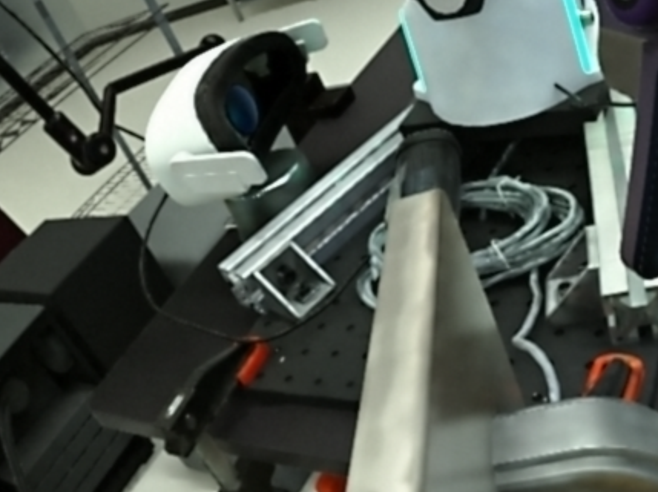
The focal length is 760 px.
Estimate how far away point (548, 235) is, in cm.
47.2
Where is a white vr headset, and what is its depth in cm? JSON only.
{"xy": [232, 89], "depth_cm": 69.8}
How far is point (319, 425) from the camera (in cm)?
48.2
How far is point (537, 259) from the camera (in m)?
0.479
